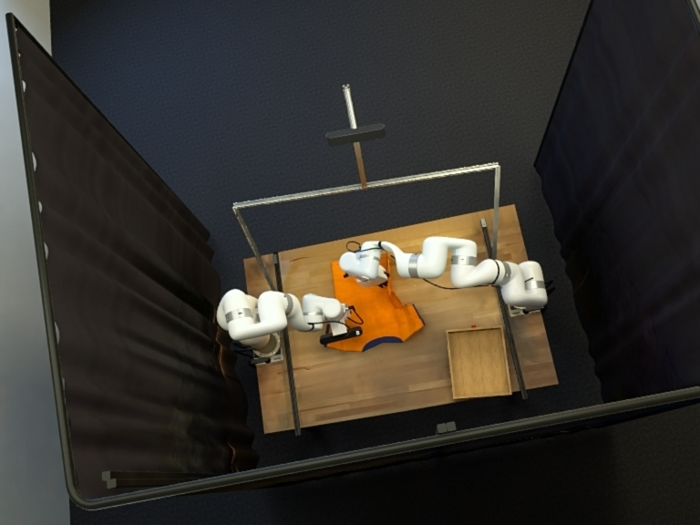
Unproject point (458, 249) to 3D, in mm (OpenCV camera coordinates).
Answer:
(384, -47, 2392)

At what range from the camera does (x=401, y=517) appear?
10.945 ft

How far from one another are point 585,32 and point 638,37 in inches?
18.06

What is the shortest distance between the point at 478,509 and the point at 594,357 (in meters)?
0.960

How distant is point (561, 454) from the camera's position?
10.967 ft

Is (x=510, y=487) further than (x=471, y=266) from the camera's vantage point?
Yes

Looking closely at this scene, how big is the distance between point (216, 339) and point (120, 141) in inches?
45.60

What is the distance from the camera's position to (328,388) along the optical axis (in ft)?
9.075

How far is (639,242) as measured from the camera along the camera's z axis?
2.492 m

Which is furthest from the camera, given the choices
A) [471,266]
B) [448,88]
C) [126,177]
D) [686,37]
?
[448,88]

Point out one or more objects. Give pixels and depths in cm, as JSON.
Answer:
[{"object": "box", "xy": [480, 372], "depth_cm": 271.5}]

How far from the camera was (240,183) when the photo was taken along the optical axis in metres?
3.984

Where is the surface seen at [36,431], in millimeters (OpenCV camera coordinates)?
(-1570, 845, 3360)

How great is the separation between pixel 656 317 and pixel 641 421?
1.068 meters

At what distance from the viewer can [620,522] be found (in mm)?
3222

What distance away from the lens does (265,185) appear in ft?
13.000

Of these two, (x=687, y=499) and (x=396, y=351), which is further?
(x=687, y=499)

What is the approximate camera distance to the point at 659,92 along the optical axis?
2092 mm
